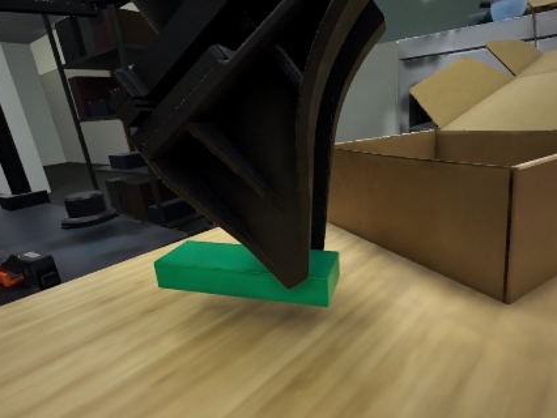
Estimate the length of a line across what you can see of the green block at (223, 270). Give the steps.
Real size ≈ 9.2 cm
Edges: (154, 265), (338, 279)
Apparent size = √((338 - 154)² + (279 - 265)²) = 185 px
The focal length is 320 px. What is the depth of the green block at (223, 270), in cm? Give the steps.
Depth = focal length × real size / apparent size = 320 × 9.2 / 185 = 15.9 cm
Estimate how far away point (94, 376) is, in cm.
14.2
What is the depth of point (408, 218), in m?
0.206
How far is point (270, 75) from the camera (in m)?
0.116
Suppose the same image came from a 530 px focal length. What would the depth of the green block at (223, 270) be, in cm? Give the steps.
Depth = focal length × real size / apparent size = 530 × 9.2 / 185 = 26.4 cm
